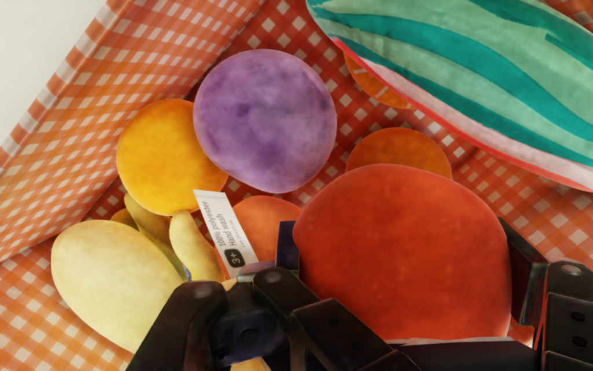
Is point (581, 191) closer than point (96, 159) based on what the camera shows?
Yes

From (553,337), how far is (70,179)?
19.0 cm

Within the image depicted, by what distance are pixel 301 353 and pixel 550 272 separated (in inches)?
2.84

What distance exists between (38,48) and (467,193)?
0.715 feet

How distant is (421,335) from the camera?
0.393 feet

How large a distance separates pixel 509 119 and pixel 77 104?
133mm

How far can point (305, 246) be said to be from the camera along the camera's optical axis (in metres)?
0.138

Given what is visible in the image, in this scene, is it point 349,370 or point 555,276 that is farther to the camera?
point 555,276

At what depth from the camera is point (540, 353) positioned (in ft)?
0.312

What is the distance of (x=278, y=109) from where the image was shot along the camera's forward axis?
15.8 cm

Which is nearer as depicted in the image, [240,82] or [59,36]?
[240,82]

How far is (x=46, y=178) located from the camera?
17.5 centimetres

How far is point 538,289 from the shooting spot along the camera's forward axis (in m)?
0.127

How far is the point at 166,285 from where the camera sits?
20.3cm

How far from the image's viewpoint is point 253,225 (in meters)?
0.194

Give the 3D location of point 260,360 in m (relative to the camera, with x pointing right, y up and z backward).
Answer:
(-0.010, -0.049, -0.125)

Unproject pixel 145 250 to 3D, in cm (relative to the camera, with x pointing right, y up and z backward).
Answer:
(-7.1, -3.0, -20.6)
